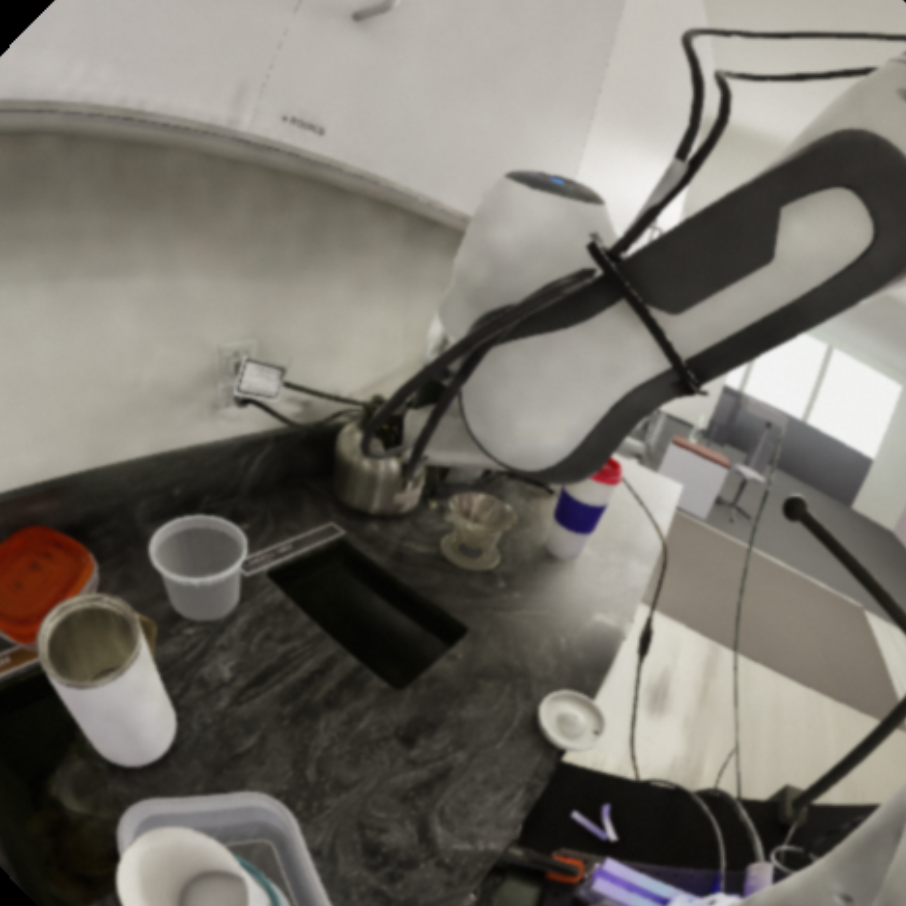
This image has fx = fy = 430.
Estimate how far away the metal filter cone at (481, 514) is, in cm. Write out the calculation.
Physical span ≈ 10.4 cm
Edge pixels: (448, 503), (513, 525)
Apparent span = √((513 - 448)² + (525 - 503)²) = 69 px
Distance = focal length × physical span / apparent span = 430 × 10.4 / 69 = 64.8 cm
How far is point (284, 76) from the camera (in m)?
0.156
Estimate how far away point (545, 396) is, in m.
0.184
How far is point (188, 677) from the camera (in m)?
0.329
